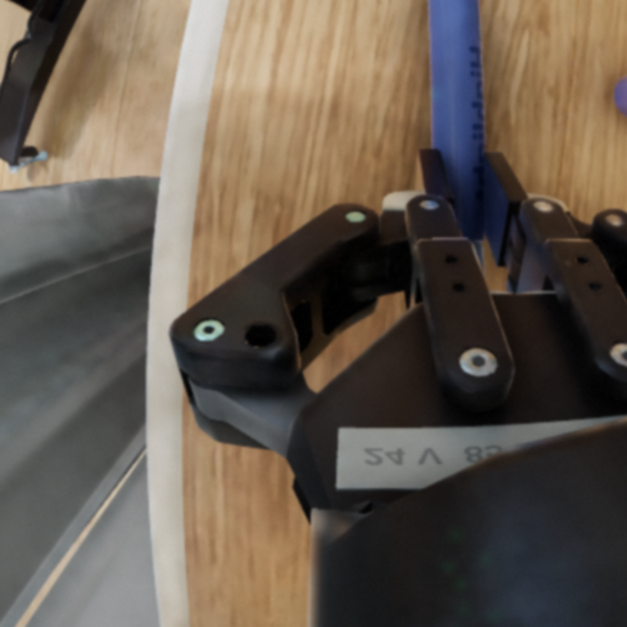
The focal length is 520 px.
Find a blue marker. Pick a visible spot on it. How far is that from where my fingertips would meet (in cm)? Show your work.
Where the fingertips would meet: pixel (457, 178), depth ≈ 17.1 cm
Blue marker: pixel (464, 47), depth ≈ 16.1 cm
Forward = object depth − fingertip depth = 16.1 − 17.1 = -1.0 cm
Right of the fingertips ≈ 0.2 cm
Down from the fingertips ≈ -4.2 cm
Distance = √(forward² + right² + down²) = √((-1.0)² + 0.2² + (-4.2)²) = 4.3 cm
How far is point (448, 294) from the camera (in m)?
0.089
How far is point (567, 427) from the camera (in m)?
0.072
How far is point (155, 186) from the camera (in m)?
0.512
